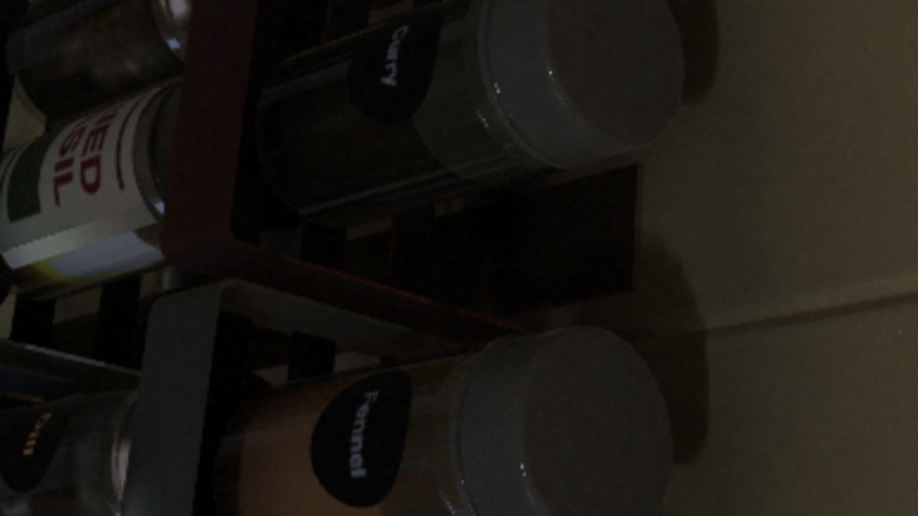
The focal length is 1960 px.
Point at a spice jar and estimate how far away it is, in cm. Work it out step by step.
Location: (614, 89)
Edges: (438, 0), (500, 187)
Size in the image = √((500 − 438)² + (187 − 0)²) = 197 px
Physical size ≈ 4.2 cm
Distance = focal length × physical size / size in the image = 1960 × 4.2 / 197 = 41.8 cm
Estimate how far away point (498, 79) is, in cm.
38.9
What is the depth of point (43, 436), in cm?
47.4
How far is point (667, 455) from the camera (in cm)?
37.7
